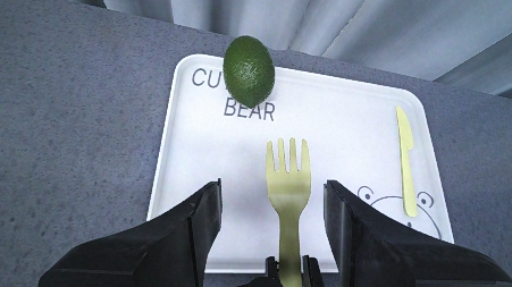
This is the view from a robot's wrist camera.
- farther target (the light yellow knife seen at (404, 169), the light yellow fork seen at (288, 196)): The light yellow knife
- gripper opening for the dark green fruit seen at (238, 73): 6.1cm
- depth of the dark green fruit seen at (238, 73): 26.7cm
